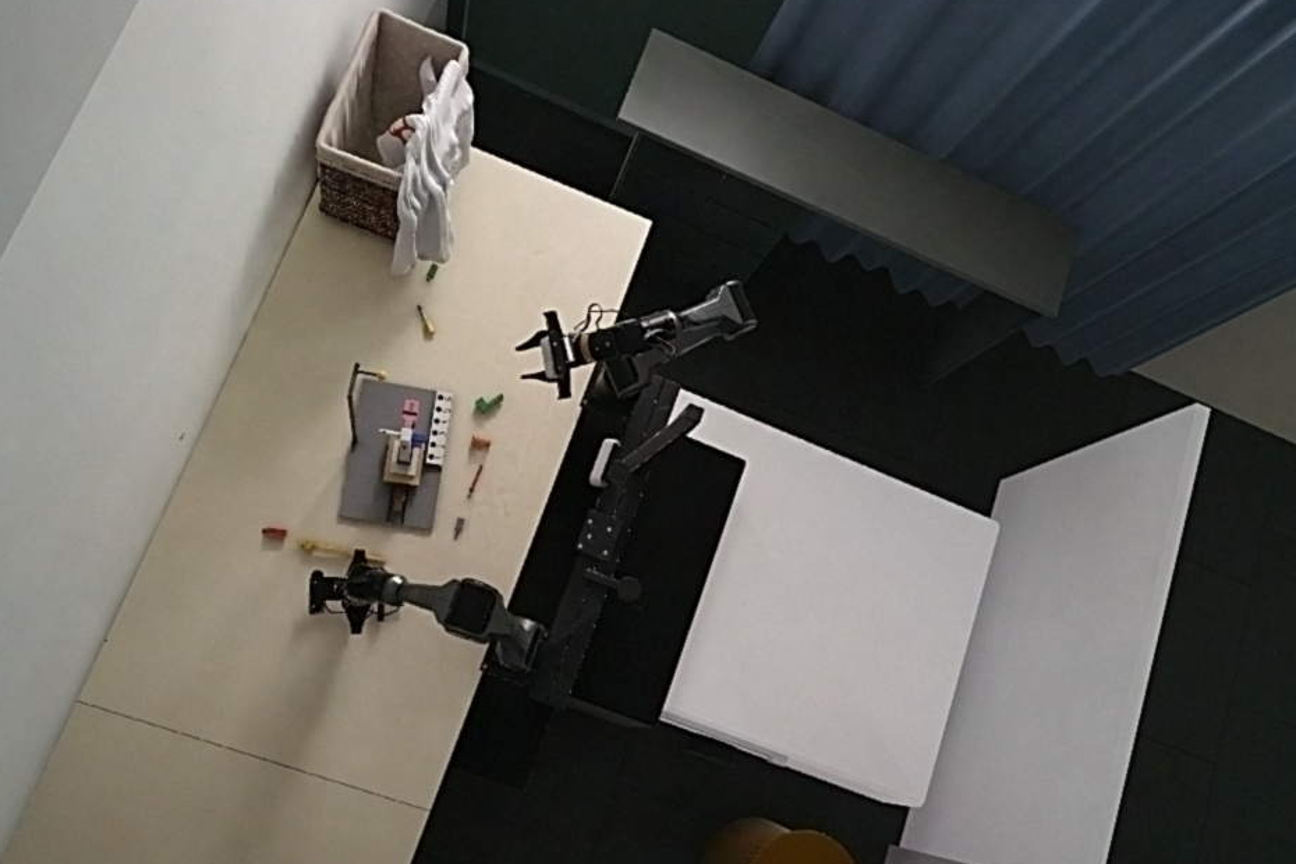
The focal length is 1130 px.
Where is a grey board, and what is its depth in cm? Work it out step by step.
Position in the image: (372, 488)
Edges: (380, 522), (402, 384)
Apparent span = √((402 - 380)² + (522 - 384)²) = 140 px
True span ≈ 29.8 cm
Depth = focal length · true span / apparent span = 1130 · 29.8 / 140 = 240.5 cm
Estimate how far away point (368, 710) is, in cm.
226.2
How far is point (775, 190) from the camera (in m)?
2.702
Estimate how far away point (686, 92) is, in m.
2.684
